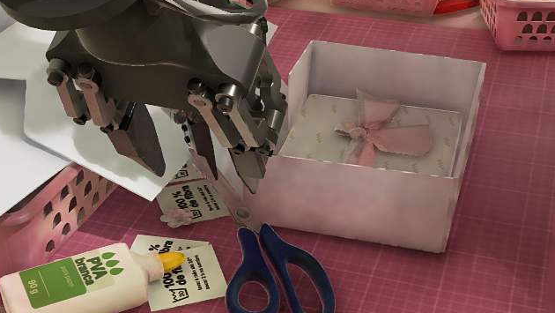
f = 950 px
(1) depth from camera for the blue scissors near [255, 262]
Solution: 70.1 centimetres
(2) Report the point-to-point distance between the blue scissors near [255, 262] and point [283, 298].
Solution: 3.6 centimetres
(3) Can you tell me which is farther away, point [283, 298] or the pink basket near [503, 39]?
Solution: the pink basket near [503, 39]
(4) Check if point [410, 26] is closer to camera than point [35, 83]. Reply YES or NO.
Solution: NO
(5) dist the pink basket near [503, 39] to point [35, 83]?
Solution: 53.4 centimetres
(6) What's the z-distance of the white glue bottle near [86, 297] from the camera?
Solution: 66.9 centimetres
